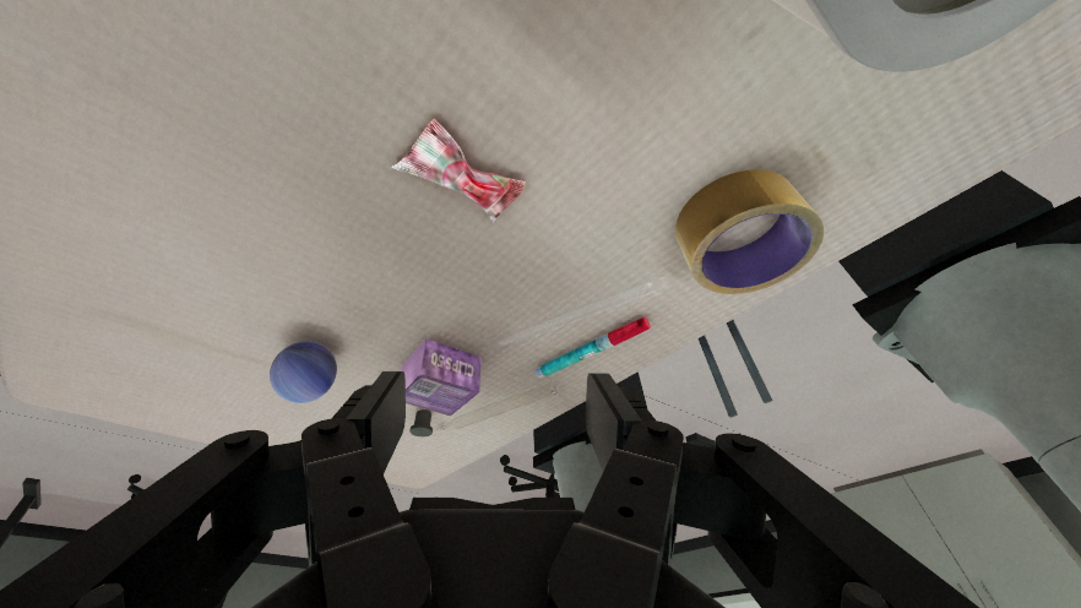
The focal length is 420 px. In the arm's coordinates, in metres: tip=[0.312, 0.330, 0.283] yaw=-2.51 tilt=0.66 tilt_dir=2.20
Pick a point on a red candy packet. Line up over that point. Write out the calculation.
Red candy packet: at (443, 157)
Going straight down, the gripper lands at: (501, 131)
Gap right in the picture: about -0.041 m
Gap up in the picture: about -0.017 m
Picture right, in the arm's axes = (cos(yaw), sin(yaw)) = (cos(-2.51), sin(-2.51)) = (-0.807, -0.590)
Picture up, in the arm's axes = (-sin(yaw), cos(yaw)) = (0.590, -0.807)
Move = gap right * picture right + gap up * picture up = -0.041 * (-0.807, -0.590) + (-0.017) * (0.590, -0.807) = (0.023, 0.038) m
Target = tip + move = (0.312, 0.330) + (0.023, 0.038) = (0.335, 0.368) m
Length of the move = sqrt(0.023^2 + 0.038^2) = 0.044 m
Lined up before the move (within 0.02 m)? 0.044 >= 0.02, so no
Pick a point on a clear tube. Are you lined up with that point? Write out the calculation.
Clear tube: at (495, 408)
Going straight down, the gripper lands at: (501, 131)
Gap right in the picture: about -0.004 m
Gap up in the picture: about -0.381 m
Picture right, in the arm's axes = (cos(yaw), sin(yaw)) = (cos(-2.51), sin(-2.51)) = (-0.807, -0.590)
Picture up, in the arm's axes = (-sin(yaw), cos(yaw)) = (0.590, -0.807)
Move = gap right * picture right + gap up * picture up = -0.004 * (-0.807, -0.590) + (-0.381) * (0.590, -0.807) = (-0.222, 0.310) m
Target = tip + move = (0.312, 0.330) + (-0.222, 0.310) = (0.090, 0.640) m
Length of the move = sqrt((-0.222)^2 + 0.310^2) = 0.381 m
Lined up (within 0.02 m)? 0.381 >= 0.02, so no
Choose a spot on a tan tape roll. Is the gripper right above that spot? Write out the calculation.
Tan tape roll: at (777, 193)
Going straight down, the gripper lands at: (501, 131)
Gap right in the picture: about 0.192 m
Gap up in the picture: about -0.025 m
Picture right, in the arm's axes = (cos(yaw), sin(yaw)) = (cos(-2.51), sin(-2.51)) = (-0.807, -0.590)
Picture up, in the arm's axes = (-sin(yaw), cos(yaw)) = (0.590, -0.807)
Move = gap right * picture right + gap up * picture up = 0.192 * (-0.807, -0.590) + (-0.025) * (0.590, -0.807) = (-0.170, -0.093) m
Target = tip + move = (0.312, 0.330) + (-0.170, -0.093) = (0.142, 0.237) m
Length of the move = sqrt((-0.170)^2 + (-0.093)^2) = 0.194 m
Lined up (within 0.02 m)? 0.194 >= 0.02, so no
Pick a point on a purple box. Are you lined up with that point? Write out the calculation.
Purple box: at (425, 375)
Going straight down, the gripper lands at: (501, 131)
Gap right in the picture: about -0.074 m
Gap up in the picture: about -0.246 m
Picture right, in the arm's axes = (cos(yaw), sin(yaw)) = (cos(-2.51), sin(-2.51)) = (-0.807, -0.590)
Picture up, in the arm's axes = (-sin(yaw), cos(yaw)) = (0.590, -0.807)
Move = gap right * picture right + gap up * picture up = -0.074 * (-0.807, -0.590) + (-0.246) * (0.590, -0.807) = (-0.085, 0.242) m
Target = tip + move = (0.312, 0.330) + (-0.085, 0.242) = (0.227, 0.572) m
Length of the move = sqrt((-0.085)^2 + 0.242^2) = 0.256 m
Lined up (within 0.02 m)? 0.256 >= 0.02, so no
